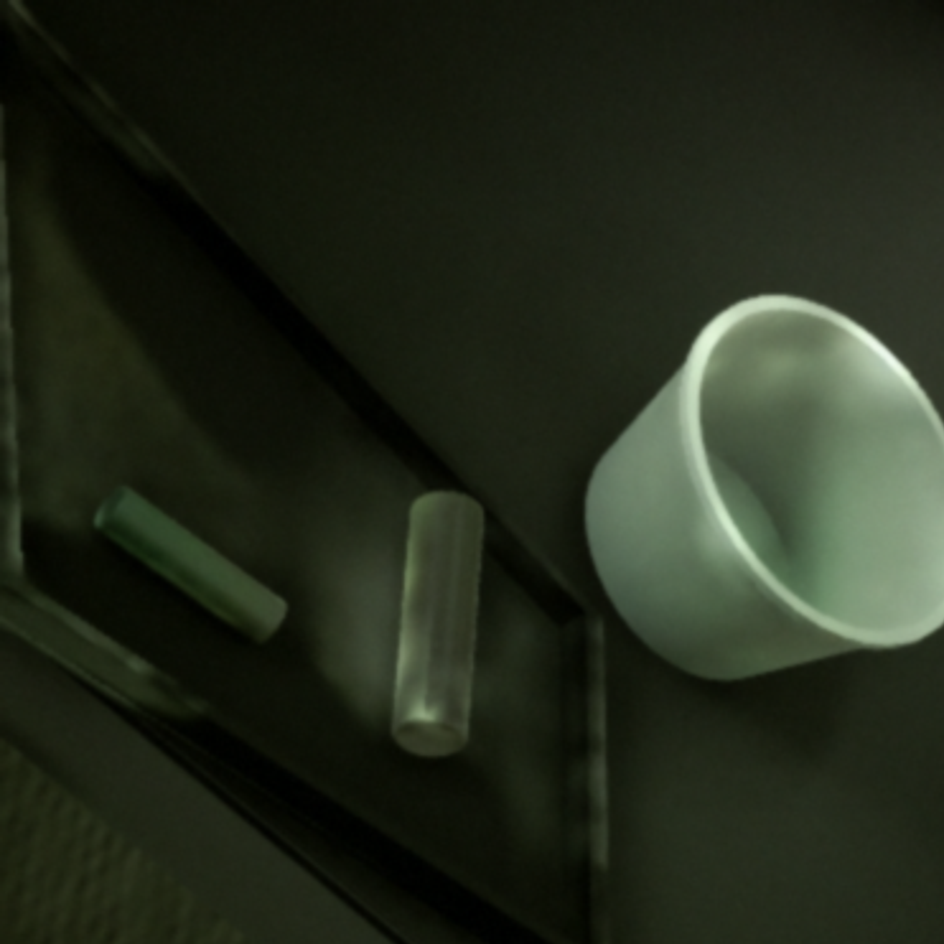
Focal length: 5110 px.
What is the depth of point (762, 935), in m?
0.86
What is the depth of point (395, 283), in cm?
86.7
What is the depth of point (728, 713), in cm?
87.8
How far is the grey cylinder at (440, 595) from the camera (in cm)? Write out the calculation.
Physical size ≈ 4.5 cm
Edge pixels: (428, 755), (448, 491)
Size in the image = √((448 − 428)² + (755 − 491)²) = 265 px
Depth = focal length × physical size / size in the image = 5110 × 4.5 / 265 = 86.8 cm
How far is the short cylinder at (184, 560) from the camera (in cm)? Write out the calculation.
Physical size ≈ 3.4 cm
Edge pixels: (104, 502), (277, 628)
Size in the image = √((277 − 104)² + (628 − 502)²) = 214 px
Depth = focal length × physical size / size in the image = 5110 × 3.4 / 214 = 81.2 cm
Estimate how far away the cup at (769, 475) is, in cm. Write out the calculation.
Physical size ≈ 6.1 cm
Edge pixels: (736, 305), (806, 661)
Size in the image = √((806 − 736)² + (661 − 305)²) = 363 px
Depth = focal length × physical size / size in the image = 5110 × 6.1 / 363 = 85.9 cm
